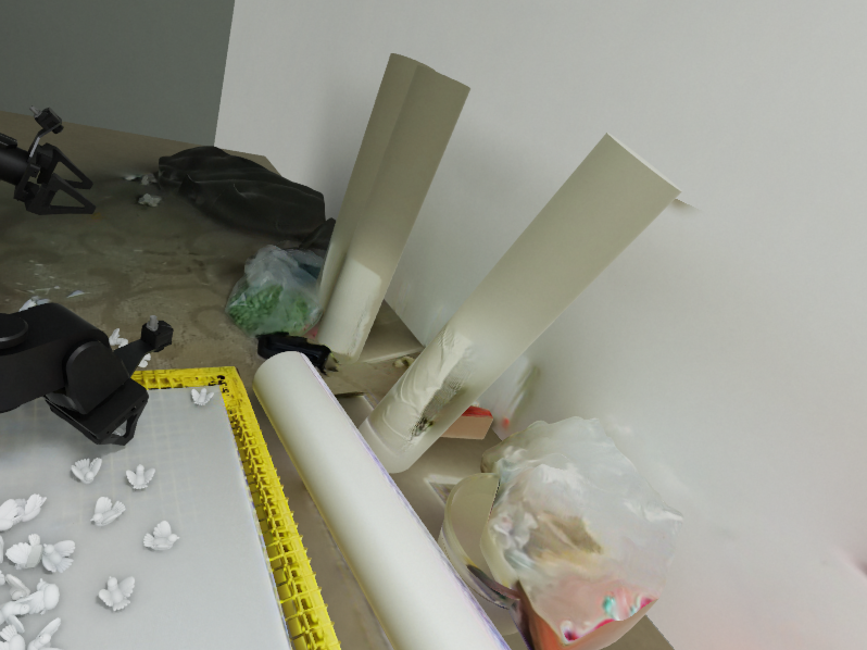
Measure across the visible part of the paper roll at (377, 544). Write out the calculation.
True size ≈ 9.4 cm
Endpoints: (348, 565), (418, 516)
Size in pixels = √((418 - 348)² + (565 - 516)²) = 85 px
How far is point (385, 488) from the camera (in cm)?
62.9
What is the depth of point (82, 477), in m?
0.58
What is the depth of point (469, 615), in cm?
51.8
